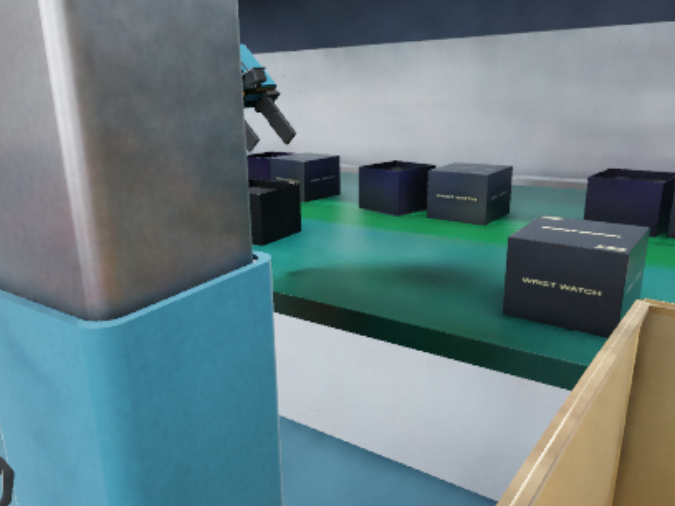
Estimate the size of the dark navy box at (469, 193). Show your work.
Real size ~ 12.7 cm
Edge pixels: (427, 190), (510, 196)
Size in the image = sqrt((510 - 427)**2 + (196 - 190)**2) = 83 px
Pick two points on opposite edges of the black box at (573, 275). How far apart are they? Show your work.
Real size ~ 11.7 cm
Edge pixels: (506, 267), (641, 284)
Size in the image = sqrt((641 - 506)**2 + (284 - 267)**2) = 136 px
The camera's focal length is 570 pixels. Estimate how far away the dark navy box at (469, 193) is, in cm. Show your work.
Depth = focal length * real size / size in the image = 570 * 12.7 / 83 = 87.2 cm
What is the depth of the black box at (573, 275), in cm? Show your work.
Depth = focal length * real size / size in the image = 570 * 11.7 / 136 = 49.0 cm
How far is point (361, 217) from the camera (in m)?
0.885
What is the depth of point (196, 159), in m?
0.315
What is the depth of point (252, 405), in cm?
37.5
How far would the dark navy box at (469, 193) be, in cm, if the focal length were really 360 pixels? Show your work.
Depth = focal length * real size / size in the image = 360 * 12.7 / 83 = 55.1 cm
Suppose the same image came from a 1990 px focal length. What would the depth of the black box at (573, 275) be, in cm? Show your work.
Depth = focal length * real size / size in the image = 1990 * 11.7 / 136 = 171.2 cm
